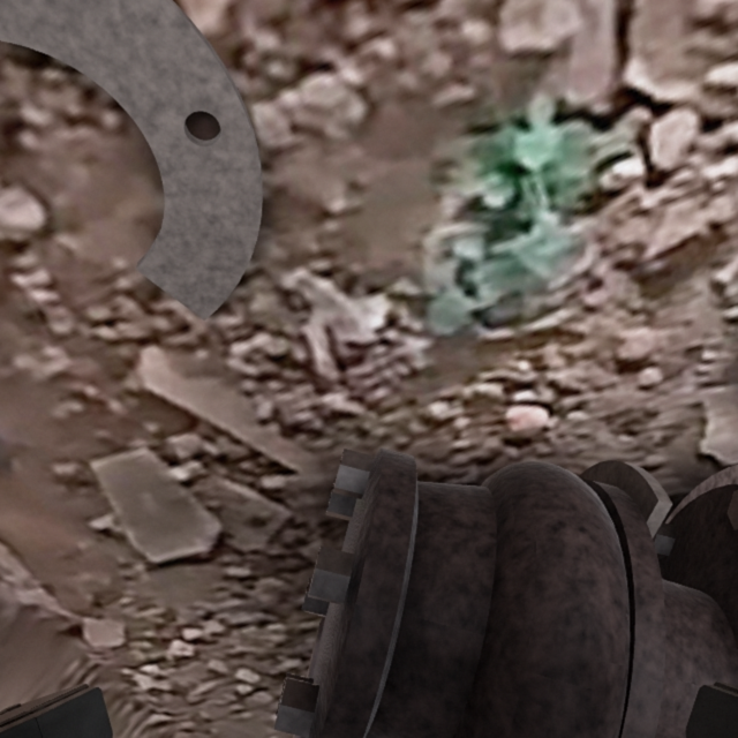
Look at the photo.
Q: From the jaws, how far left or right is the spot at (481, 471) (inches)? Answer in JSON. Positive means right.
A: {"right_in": 1.2}
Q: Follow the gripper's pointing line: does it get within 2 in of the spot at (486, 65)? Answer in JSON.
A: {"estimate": false}
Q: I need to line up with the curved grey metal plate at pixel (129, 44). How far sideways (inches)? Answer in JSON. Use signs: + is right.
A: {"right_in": -1.8}
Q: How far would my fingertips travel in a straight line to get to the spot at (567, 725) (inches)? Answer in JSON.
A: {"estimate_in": 1.6}
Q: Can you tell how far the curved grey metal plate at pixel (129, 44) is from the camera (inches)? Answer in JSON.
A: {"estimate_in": 4.5}
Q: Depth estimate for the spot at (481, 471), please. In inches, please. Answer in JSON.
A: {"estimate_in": 7.7}
